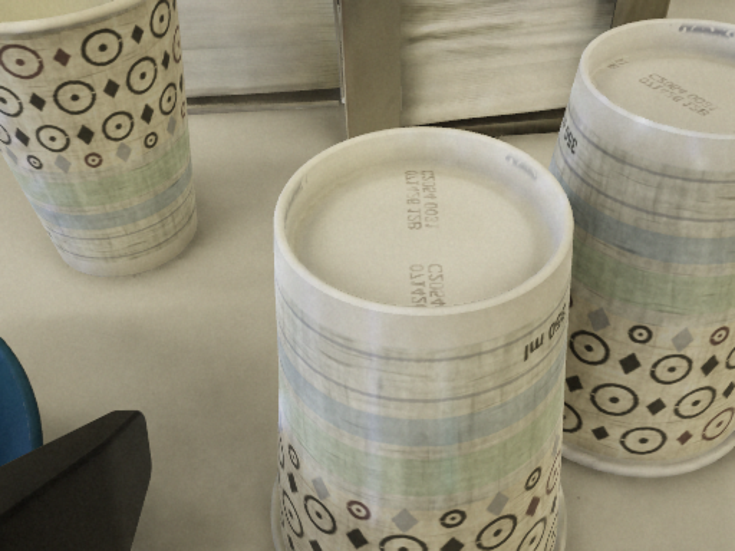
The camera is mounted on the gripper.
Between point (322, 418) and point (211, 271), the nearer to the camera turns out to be point (322, 418).
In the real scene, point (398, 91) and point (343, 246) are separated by 7.9 inches, point to point.
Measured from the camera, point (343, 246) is 6.3 inches away.
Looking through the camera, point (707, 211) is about 7.2 inches away.
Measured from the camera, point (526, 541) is 7.5 inches away.
